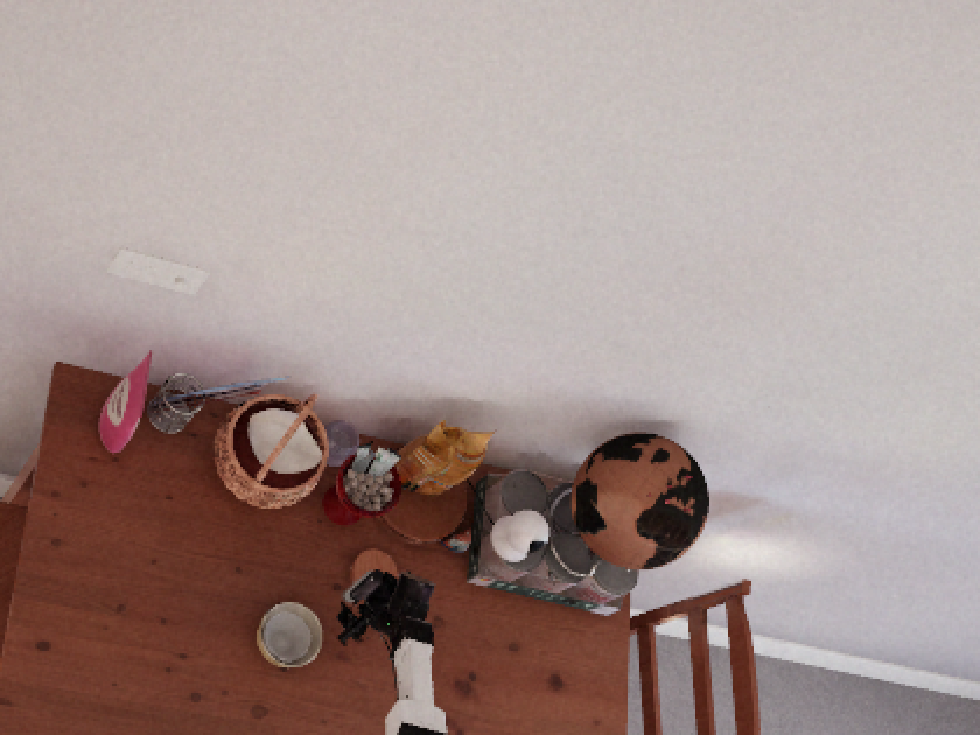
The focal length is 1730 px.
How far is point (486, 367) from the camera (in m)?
2.979
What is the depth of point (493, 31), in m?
2.101
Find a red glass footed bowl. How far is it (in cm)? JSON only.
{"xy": [334, 498], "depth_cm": 319.1}
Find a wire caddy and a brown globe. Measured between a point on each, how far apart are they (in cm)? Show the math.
Wire caddy: pixel (164, 421), depth ≈ 310.8 cm
Brown globe: pixel (652, 486), depth ≈ 302.4 cm
Offset in the image plane ≈ 87.7 cm
Depth offset = 310.8 - 302.4 = 8.4 cm
Total distance = √(offset in the image plane² + depth offset²) = √(87.7² + 8.4²) = 88.1 cm
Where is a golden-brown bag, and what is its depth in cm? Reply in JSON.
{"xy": [463, 453], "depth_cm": 309.7}
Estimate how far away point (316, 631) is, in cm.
305.1
